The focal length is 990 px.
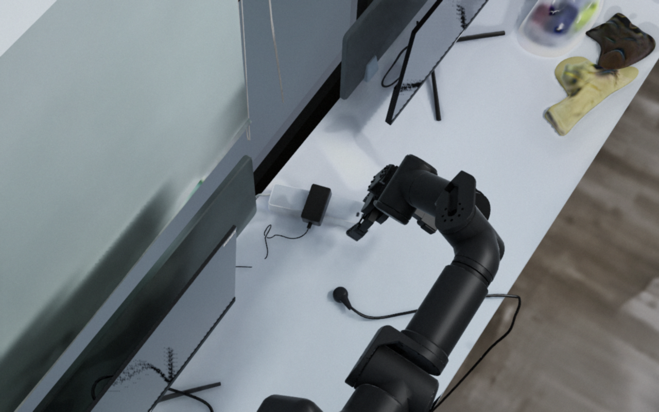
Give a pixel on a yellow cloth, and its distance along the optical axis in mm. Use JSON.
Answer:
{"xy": [583, 79], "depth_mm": 2526}

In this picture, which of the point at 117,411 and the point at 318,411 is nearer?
the point at 318,411

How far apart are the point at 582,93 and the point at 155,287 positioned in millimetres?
1187

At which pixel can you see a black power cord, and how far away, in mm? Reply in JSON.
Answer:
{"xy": [478, 361], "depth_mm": 2535}

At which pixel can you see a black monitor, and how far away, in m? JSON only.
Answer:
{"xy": [436, 24], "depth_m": 2.146}

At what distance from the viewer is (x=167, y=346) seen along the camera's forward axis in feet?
6.03

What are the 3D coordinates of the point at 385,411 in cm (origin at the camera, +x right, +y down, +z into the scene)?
(8.8, 32.1, 155.1)

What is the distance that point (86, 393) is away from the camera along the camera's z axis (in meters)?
1.98

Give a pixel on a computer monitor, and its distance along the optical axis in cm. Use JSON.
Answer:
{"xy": [189, 331], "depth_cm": 192.4}

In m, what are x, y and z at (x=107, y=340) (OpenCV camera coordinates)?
(-0.433, 0.262, 1.938)

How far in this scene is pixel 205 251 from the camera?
2.16 m

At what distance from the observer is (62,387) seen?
1.86 metres

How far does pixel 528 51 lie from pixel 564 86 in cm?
14.0

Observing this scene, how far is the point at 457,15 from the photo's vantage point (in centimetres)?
229.0

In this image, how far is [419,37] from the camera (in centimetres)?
206.7

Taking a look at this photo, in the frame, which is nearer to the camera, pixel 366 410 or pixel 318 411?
pixel 318 411

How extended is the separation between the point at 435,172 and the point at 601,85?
0.79m

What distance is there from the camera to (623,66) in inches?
100.81

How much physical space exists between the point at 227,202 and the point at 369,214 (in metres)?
0.31

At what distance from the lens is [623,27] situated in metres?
2.60

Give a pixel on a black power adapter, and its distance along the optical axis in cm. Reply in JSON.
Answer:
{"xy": [315, 203], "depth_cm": 227.4}

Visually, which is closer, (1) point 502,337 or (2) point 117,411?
(2) point 117,411

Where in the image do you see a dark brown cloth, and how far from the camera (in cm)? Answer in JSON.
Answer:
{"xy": [625, 38], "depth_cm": 258.4}
